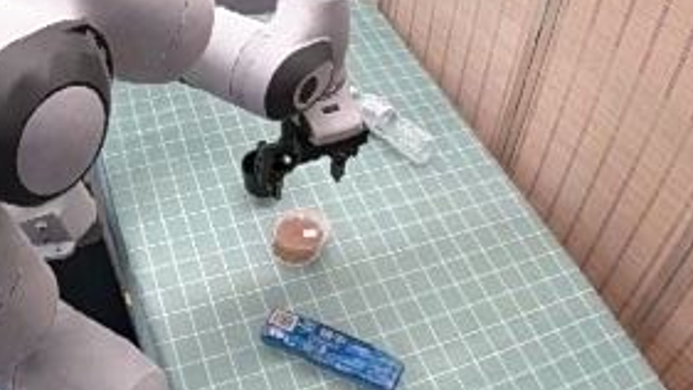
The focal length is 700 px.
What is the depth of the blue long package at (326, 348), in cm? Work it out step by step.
Actual size ≈ 21.5 cm
Endpoints: (264, 321), (399, 379)
Size in pixels = √((399 - 264)² + (379 - 321)²) = 147 px
Distance from the camera = focal length · actual size / size in pixels = 700 · 21.5 / 147 = 102.4 cm
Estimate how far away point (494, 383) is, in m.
1.018
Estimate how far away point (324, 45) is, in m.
0.745
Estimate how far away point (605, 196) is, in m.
1.272
